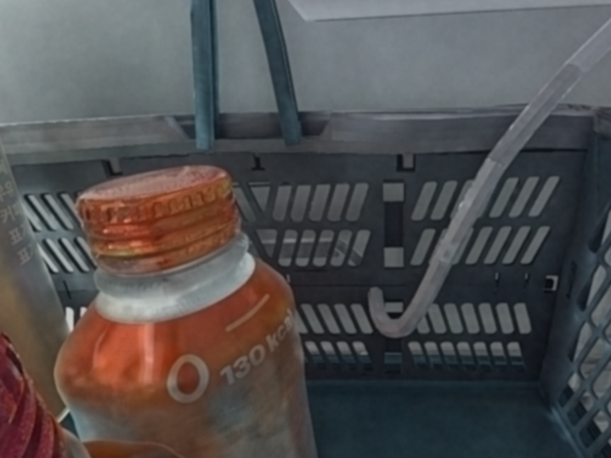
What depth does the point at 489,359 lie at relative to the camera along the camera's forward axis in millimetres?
164

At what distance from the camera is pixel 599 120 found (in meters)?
0.110

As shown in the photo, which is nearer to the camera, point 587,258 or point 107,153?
point 587,258

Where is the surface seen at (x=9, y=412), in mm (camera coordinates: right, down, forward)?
(-25, 16, 33)

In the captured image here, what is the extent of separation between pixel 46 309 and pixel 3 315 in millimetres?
15

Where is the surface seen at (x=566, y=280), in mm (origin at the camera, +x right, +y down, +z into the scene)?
(118, 24, 135)

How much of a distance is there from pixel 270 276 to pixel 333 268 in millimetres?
55

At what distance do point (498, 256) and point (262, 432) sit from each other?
4.74 inches

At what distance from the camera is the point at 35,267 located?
4.93 inches

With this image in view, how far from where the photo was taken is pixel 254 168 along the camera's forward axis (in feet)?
0.508

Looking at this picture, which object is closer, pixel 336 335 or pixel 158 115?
pixel 158 115

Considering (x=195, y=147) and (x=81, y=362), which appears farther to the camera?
(x=195, y=147)

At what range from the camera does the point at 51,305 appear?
0.131 meters

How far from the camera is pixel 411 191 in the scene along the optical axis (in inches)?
5.41

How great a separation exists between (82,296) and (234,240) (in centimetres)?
13.4

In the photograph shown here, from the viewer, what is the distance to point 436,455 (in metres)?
0.144

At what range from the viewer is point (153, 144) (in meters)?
0.151
